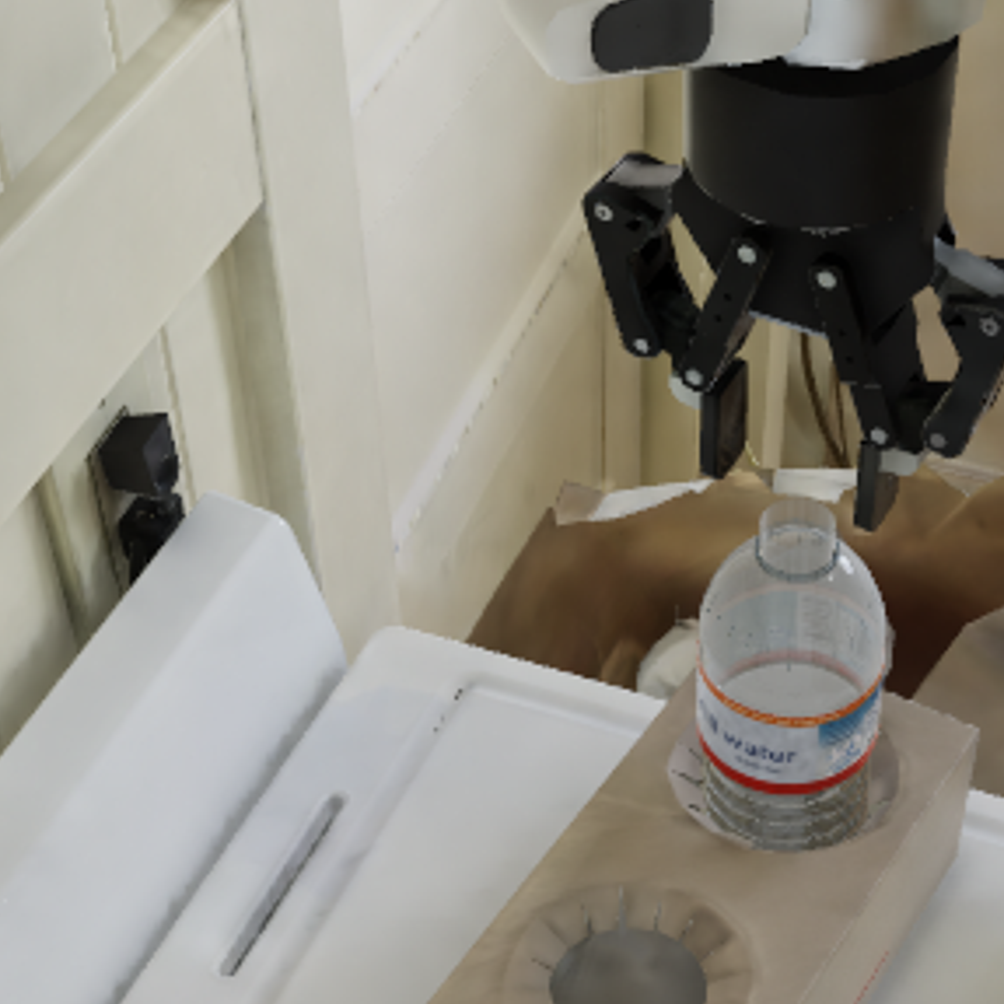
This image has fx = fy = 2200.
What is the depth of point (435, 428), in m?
1.67
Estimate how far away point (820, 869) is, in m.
0.77
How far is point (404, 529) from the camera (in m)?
1.64
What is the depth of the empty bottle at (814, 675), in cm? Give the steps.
Physical size ≈ 6.3 cm
Endpoints: (697, 675), (880, 675)
Size in the image = 880 − 697 = 183 px
Depth = focal length × physical size ÷ size in the image = 2200 × 6.3 ÷ 183 = 75.7 cm
